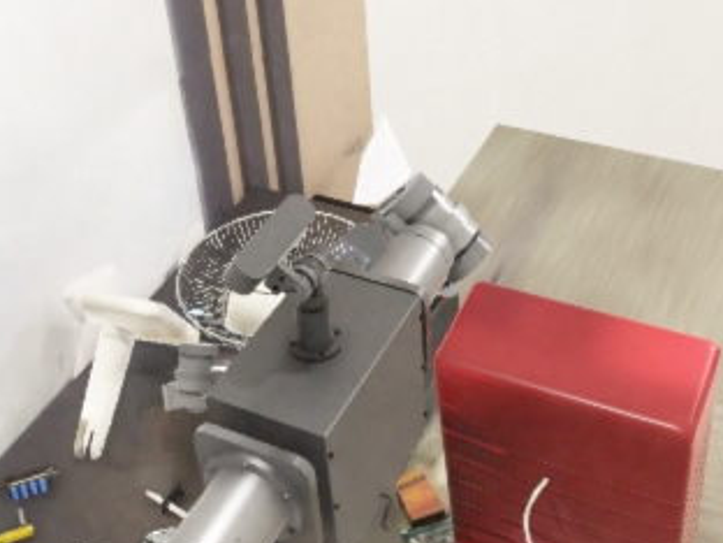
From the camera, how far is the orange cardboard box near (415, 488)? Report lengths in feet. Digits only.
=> 9.9
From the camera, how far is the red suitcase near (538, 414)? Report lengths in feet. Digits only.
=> 7.6
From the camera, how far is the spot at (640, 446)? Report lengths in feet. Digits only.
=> 7.4
